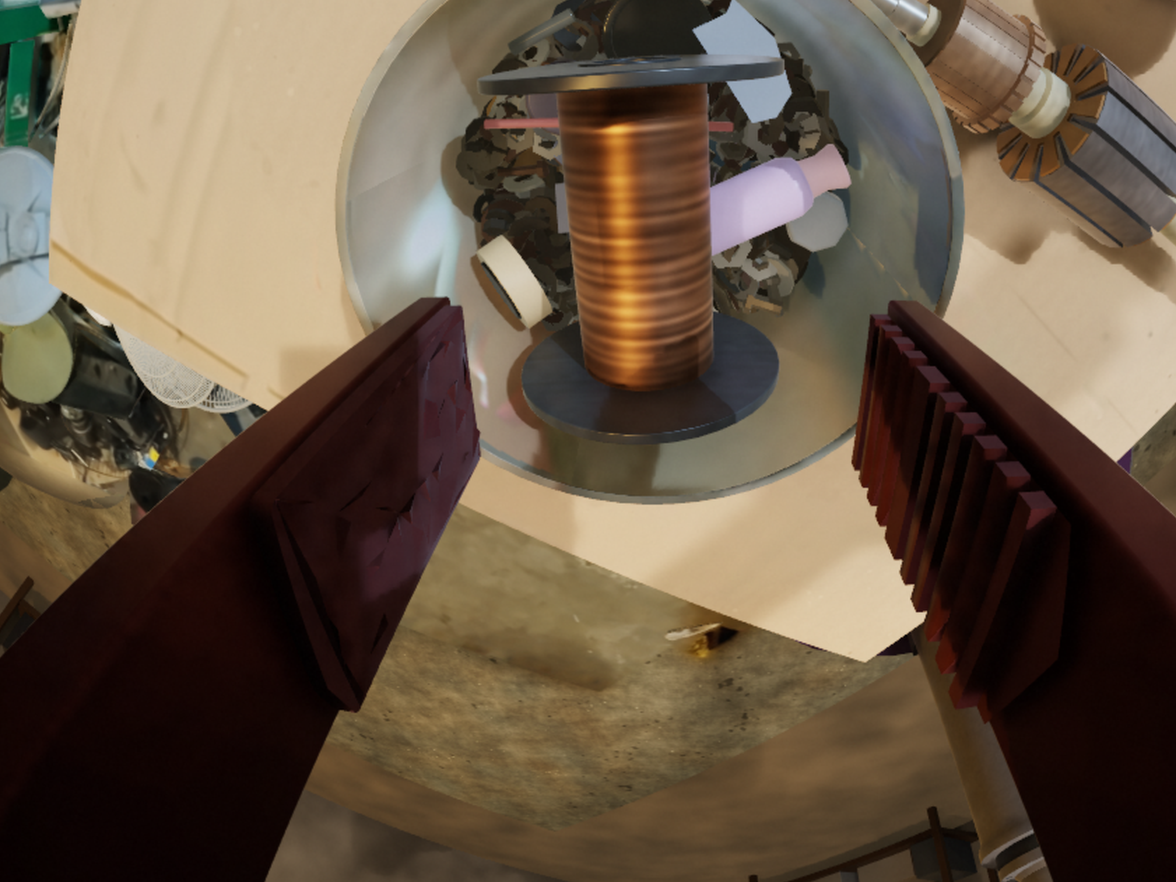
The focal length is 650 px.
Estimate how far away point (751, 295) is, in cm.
16.2
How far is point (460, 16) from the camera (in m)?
0.097
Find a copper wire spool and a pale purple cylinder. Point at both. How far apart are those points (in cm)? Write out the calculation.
Copper wire spool: at (641, 338), depth ≈ 12.1 cm
Pale purple cylinder: at (787, 182), depth ≈ 13.4 cm
Gap in the image plane ≈ 4.6 cm
Depth gap = 13.4 − 12.1 = 1.3 cm
Distance = √(gap in the image plane² + depth gap²) = √(4.6² + 1.3²) = 4.8 cm
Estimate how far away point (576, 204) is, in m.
0.113
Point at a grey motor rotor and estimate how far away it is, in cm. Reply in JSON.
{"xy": [1076, 120], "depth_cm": 13.9}
